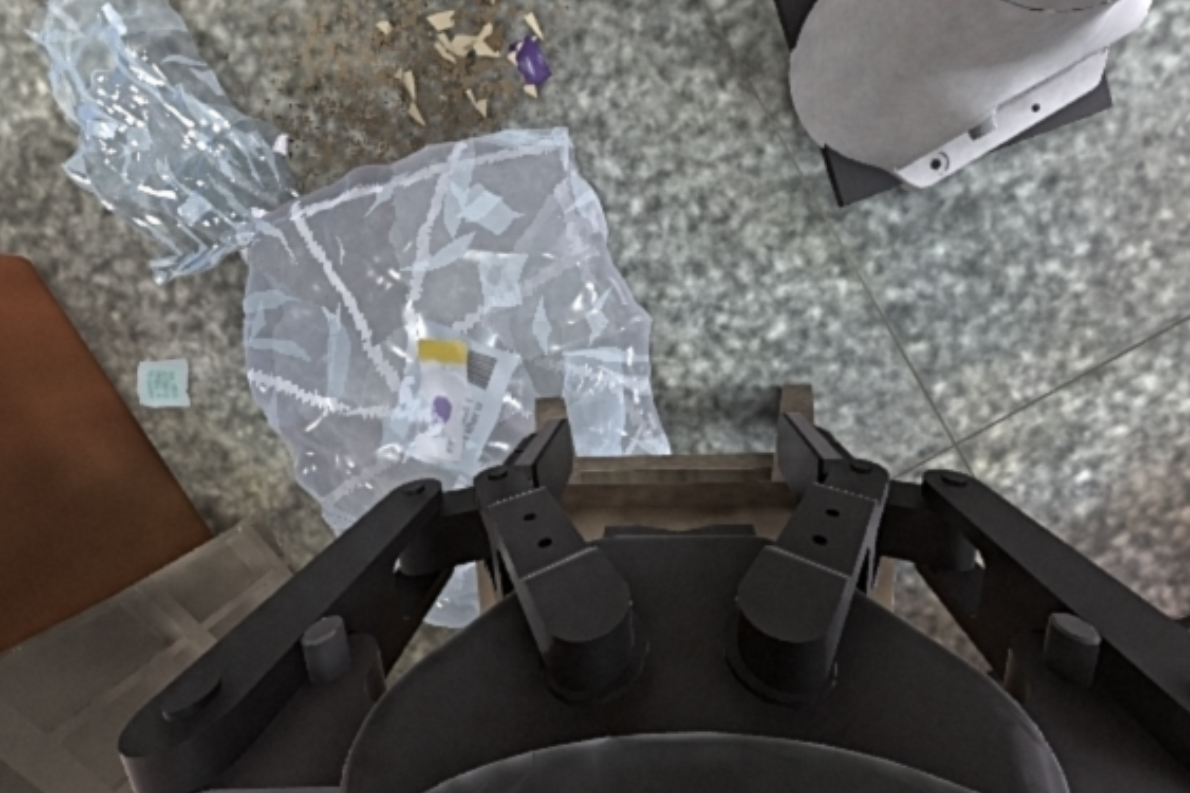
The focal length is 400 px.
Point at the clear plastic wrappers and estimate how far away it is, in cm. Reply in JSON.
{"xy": [102, 37], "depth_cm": 30.2}
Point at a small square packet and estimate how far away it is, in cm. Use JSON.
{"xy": [161, 388], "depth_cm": 34.9}
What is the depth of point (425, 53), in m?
0.317
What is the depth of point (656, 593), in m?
0.065
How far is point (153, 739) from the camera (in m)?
0.046
